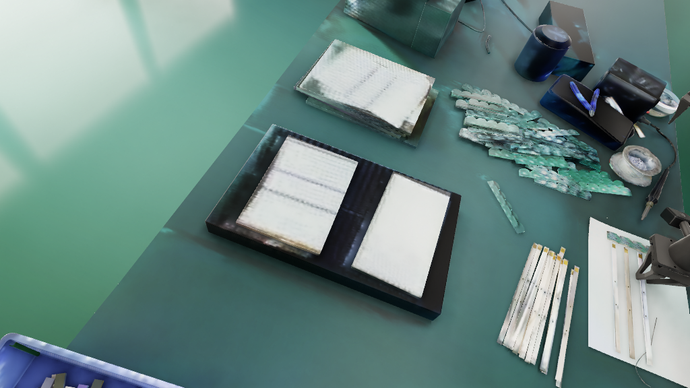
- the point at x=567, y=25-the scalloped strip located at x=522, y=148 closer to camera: the scalloped strip located at x=522, y=148
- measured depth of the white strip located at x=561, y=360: 0.683m
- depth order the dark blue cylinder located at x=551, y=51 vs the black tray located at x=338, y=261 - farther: the dark blue cylinder
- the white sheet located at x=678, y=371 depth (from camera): 0.703m
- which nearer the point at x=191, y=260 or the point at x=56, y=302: the point at x=191, y=260
